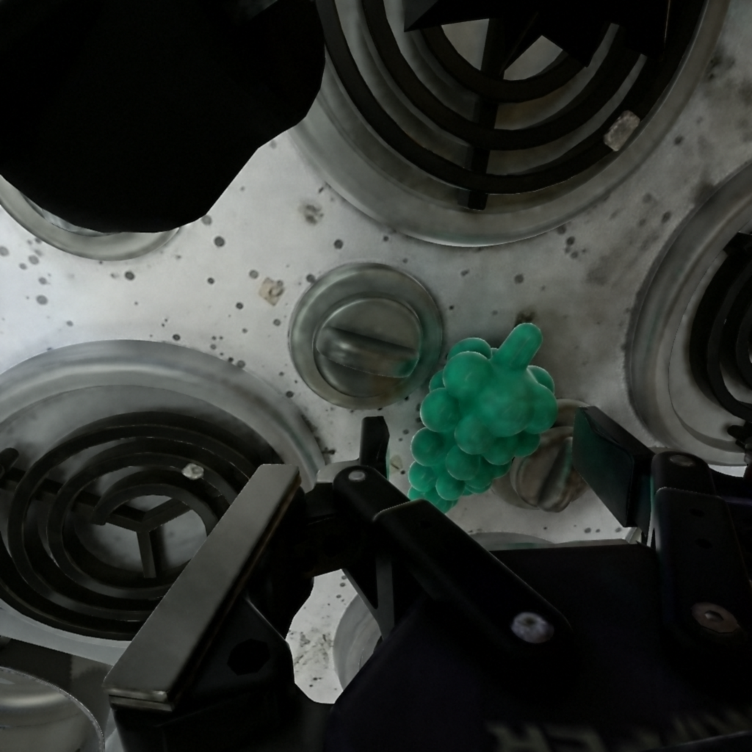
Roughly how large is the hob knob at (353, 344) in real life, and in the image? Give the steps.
True size: about 3.7 cm
Endpoints: (312, 344), (422, 344)
Size in pixels = 422 - 312 = 110 px
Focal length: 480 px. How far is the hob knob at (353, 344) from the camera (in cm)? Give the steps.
Distance = focal length * true size / size in pixels = 480 * 3.7 / 110 = 16.1 cm
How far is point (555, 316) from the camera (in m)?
0.178
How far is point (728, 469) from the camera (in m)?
0.224
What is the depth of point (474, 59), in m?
0.135
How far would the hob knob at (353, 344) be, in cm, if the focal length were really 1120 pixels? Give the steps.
Distance = focal length * true size / size in pixels = 1120 * 3.7 / 110 = 37.7 cm
